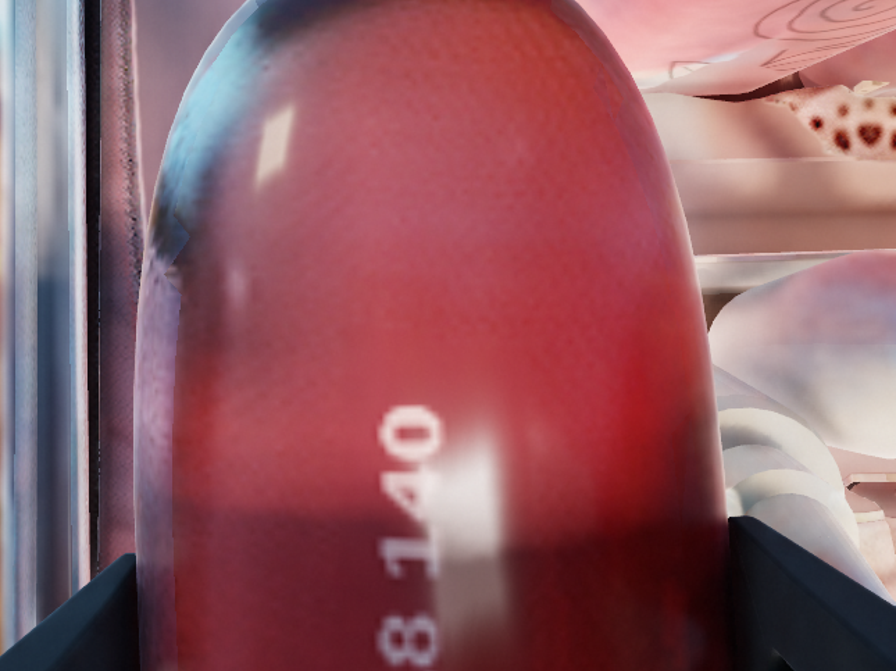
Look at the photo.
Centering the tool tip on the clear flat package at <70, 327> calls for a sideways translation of 71 millimeters to the left.
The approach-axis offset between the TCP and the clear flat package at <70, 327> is 73 millimeters.
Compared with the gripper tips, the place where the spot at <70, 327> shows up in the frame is higher.
